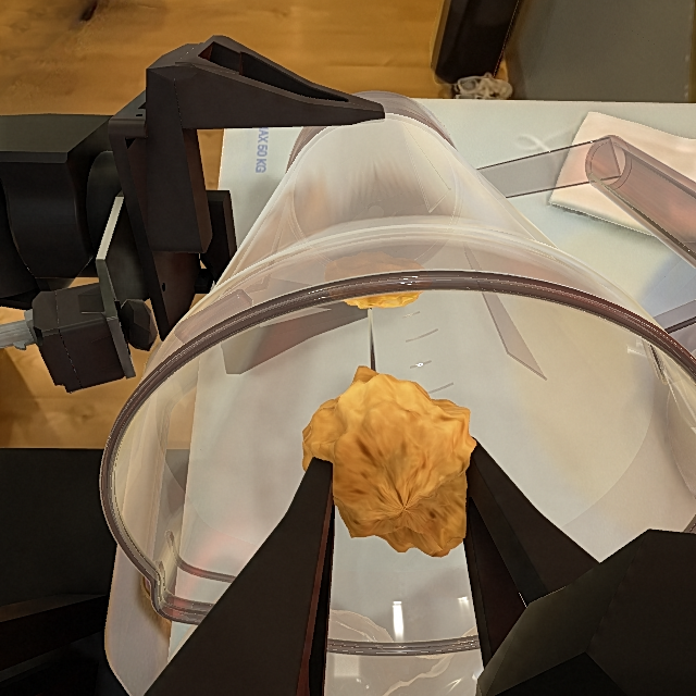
**Question:** What is the depth separation between the surface at (468,562) and the surface at (28,214), the farther of the two?
**Answer:** Around 78 mm

**Question:** Let me check the distance from the surface at (165,73) to the surface at (399,542).
**Answer:** Around 165 mm

**Question:** Quick one: how much further out is the surface at (165,73) than the surface at (399,542)?
**Answer:** Around 42 mm

**Question:** How far do you reckon the surface at (122,125) is from the surface at (73,680)?
**Answer:** Around 815 mm

**Question:** Find the distance between the surface at (73,680) and the camera.
**Answer:** Around 718 mm

**Question:** From the camera, how far is the surface at (122,125)?
**Answer:** Around 187 mm

**Question:** how far away is the surface at (108,287) from the camera in this shot
**Answer:** Around 171 mm

